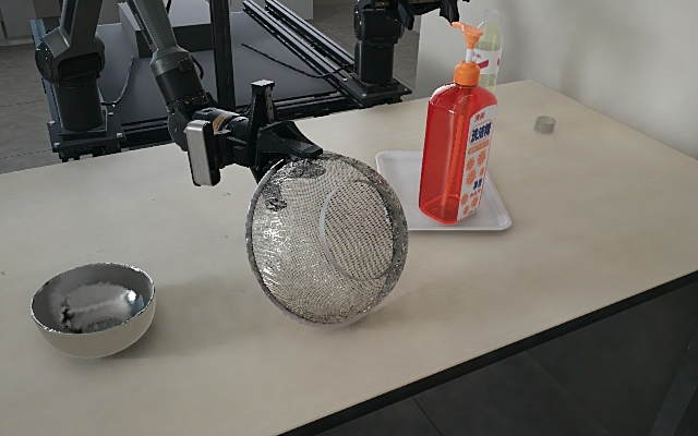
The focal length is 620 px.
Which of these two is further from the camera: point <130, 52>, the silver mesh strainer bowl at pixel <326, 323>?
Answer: point <130, 52>
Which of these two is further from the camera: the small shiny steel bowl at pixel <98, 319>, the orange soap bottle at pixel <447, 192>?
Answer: the orange soap bottle
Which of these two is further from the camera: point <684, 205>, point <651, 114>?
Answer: point <651, 114>
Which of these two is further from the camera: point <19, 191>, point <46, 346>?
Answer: point <19, 191>
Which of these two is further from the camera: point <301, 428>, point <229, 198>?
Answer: point <229, 198>
